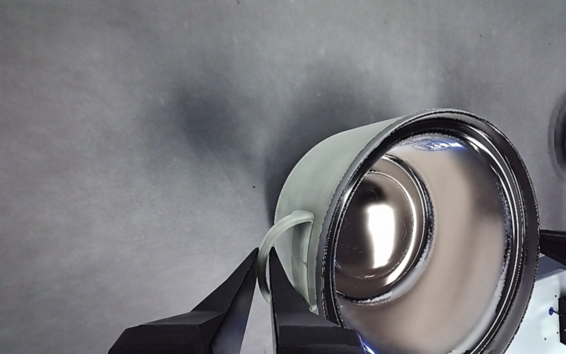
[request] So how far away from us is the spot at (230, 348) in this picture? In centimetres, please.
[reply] 8.2 centimeters.
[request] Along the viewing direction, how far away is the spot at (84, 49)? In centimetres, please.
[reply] 19.3 centimeters.
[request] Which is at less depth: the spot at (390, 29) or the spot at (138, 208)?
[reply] The spot at (138, 208).
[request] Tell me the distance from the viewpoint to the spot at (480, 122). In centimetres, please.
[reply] 15.0 centimeters.
